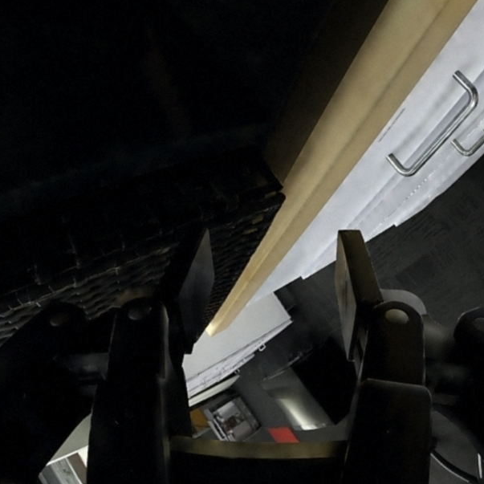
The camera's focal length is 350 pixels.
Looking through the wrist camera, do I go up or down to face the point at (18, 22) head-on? up
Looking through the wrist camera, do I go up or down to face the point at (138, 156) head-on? up
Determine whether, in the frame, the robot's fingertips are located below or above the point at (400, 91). below
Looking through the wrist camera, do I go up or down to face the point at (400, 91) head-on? up
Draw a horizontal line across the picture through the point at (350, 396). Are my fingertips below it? no
